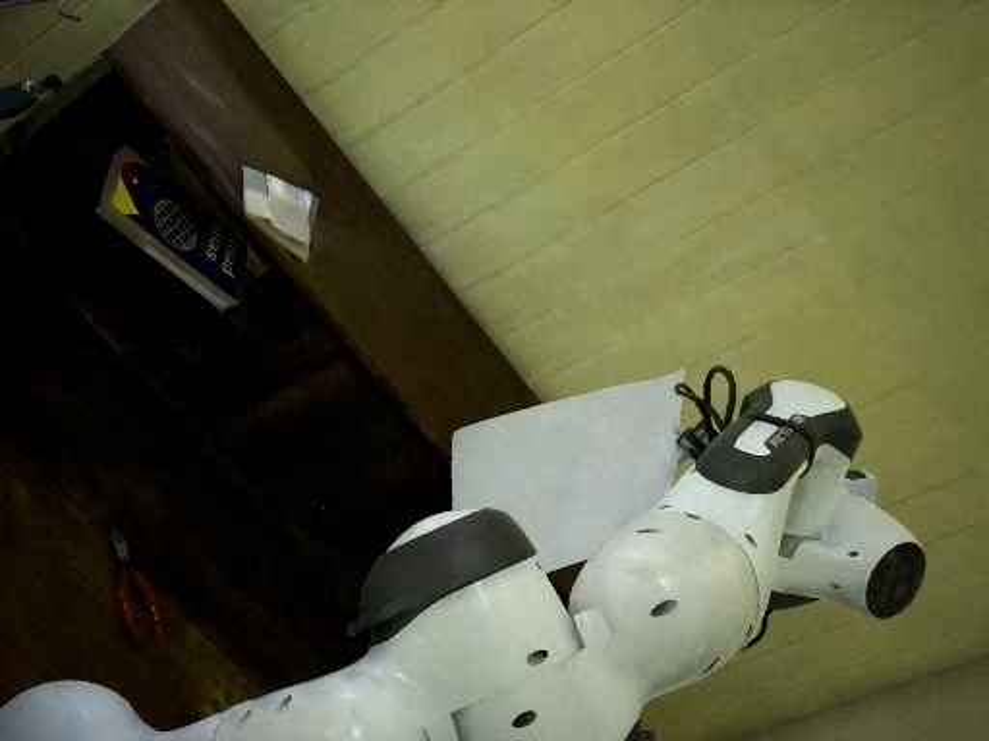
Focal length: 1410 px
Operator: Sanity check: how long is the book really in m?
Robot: I'd put the book at 0.20 m.
